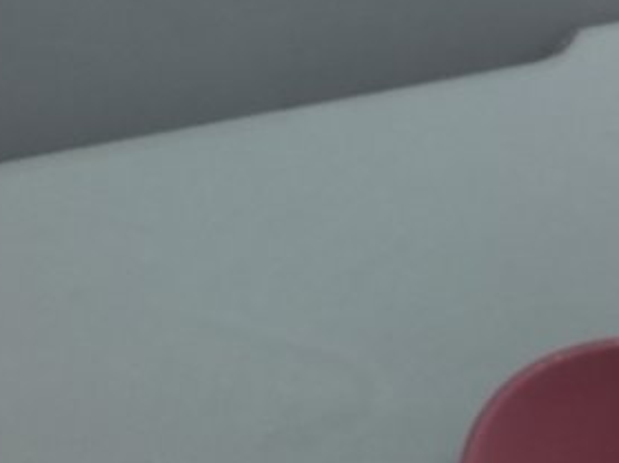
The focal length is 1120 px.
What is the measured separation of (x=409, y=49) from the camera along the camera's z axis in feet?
1.935

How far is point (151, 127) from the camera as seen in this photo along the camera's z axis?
0.534m

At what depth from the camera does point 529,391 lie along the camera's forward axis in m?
0.306

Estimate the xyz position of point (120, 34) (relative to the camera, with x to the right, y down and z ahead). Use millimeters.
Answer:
(-84, -88, 494)

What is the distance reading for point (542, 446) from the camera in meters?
0.323

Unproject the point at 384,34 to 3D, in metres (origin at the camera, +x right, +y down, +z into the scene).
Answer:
(0.039, -0.102, 0.574)

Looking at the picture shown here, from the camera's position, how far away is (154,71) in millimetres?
515

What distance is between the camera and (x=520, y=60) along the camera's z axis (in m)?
0.640

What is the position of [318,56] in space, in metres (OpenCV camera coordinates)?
(0.004, -0.089, 0.560)

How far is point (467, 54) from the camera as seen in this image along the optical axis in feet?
2.015

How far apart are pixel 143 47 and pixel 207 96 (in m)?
0.048

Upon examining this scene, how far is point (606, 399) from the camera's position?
32.8cm

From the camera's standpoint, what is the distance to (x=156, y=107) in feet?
1.734

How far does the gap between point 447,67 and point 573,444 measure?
1.054 ft
